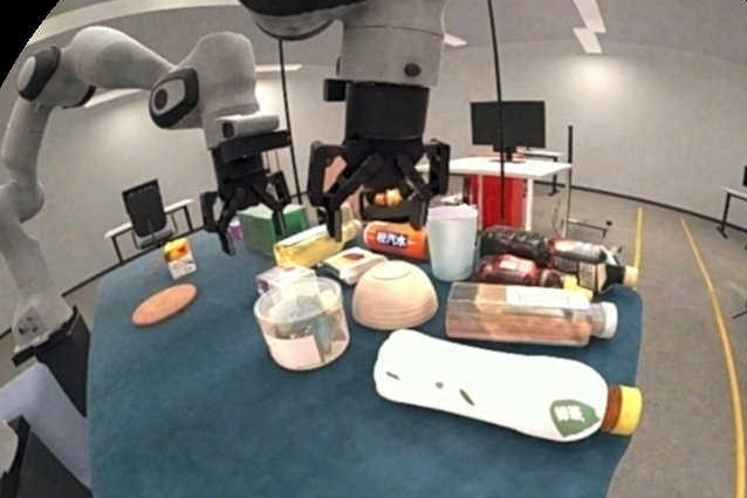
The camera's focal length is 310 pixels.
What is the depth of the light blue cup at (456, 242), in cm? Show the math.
True size ≈ 6.9 cm
Edge pixels: (428, 242), (474, 242)
Size in pixels = 474 − 428 = 46 px
Distance from the camera = focal length × true size / size in pixels = 310 × 6.9 / 46 = 46.5 cm
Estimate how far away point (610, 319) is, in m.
0.293
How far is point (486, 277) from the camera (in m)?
0.411
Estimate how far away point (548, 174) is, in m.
1.441
